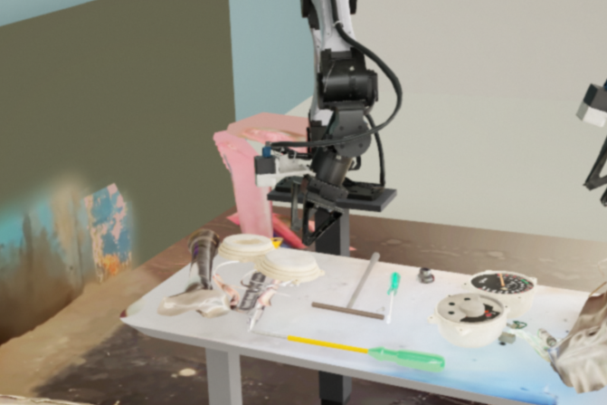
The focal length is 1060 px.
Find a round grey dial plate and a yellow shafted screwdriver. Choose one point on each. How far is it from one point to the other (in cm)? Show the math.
Round grey dial plate: at (452, 311), depth ≈ 144.9 cm
Yellow shafted screwdriver: at (422, 362), depth ≈ 138.4 cm
Difference across the image ≈ 8.5 cm
Depth difference = 144.9 - 138.4 = 6.5 cm
Straight-line distance = sqrt(difference across the image^2 + depth difference^2) = sqrt(8.5^2 + 6.5^2) = 10.7 cm
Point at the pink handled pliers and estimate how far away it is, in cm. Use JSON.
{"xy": [263, 297], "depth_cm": 161.8}
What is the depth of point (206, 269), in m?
1.673
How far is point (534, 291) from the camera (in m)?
1.493
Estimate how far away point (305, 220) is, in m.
1.629
